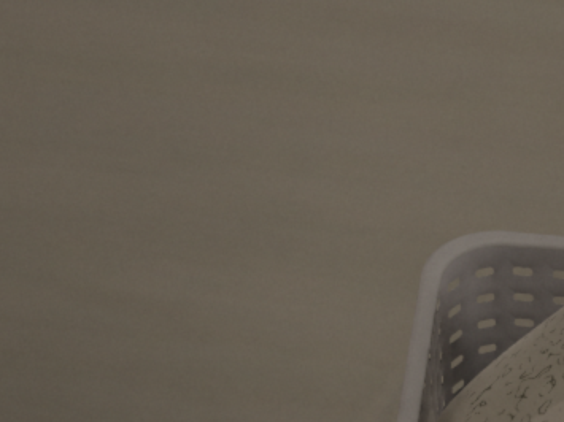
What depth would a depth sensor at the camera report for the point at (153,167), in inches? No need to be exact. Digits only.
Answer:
38
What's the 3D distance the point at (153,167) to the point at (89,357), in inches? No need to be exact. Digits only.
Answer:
3
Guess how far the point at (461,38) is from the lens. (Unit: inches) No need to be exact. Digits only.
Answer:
40
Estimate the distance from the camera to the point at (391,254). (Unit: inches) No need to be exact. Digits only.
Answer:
36
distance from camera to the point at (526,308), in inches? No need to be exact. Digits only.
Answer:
31
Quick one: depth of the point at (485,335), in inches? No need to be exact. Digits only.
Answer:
32
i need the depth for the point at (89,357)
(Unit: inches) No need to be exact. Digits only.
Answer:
35
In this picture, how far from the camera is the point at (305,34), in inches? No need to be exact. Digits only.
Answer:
40
